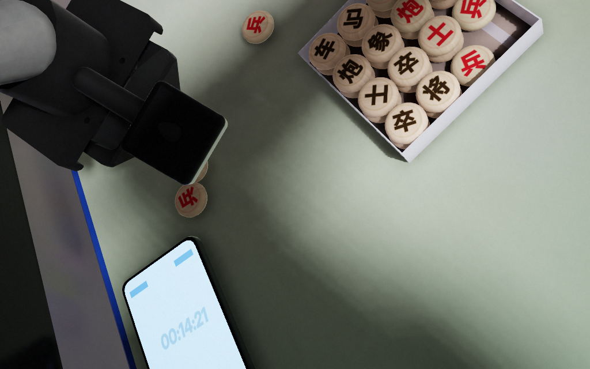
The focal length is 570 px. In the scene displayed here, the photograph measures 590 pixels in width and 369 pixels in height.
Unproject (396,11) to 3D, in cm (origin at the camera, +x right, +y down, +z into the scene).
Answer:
(6.6, -11.3, 37.4)

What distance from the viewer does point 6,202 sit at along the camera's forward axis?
0.431m

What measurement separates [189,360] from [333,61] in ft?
0.730

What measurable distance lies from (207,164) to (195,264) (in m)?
0.075

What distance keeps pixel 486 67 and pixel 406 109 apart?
53 mm

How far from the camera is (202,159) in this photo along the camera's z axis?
0.980 feet

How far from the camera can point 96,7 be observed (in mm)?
347

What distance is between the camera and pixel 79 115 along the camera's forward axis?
33.4 centimetres

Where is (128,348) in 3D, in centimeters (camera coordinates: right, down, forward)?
(-12.2, 12.0, 42.0)

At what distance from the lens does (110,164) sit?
35.7 centimetres

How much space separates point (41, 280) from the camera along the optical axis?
418 millimetres

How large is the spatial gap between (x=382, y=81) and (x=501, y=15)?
0.084m

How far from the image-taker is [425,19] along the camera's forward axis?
1.199 ft

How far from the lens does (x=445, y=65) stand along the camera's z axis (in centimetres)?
36.7

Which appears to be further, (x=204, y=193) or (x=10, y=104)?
(x=204, y=193)

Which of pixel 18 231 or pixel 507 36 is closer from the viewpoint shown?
pixel 507 36

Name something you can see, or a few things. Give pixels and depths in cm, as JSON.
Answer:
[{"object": "black phone", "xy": [185, 302], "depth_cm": 39.7}]

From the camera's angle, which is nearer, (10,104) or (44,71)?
(44,71)
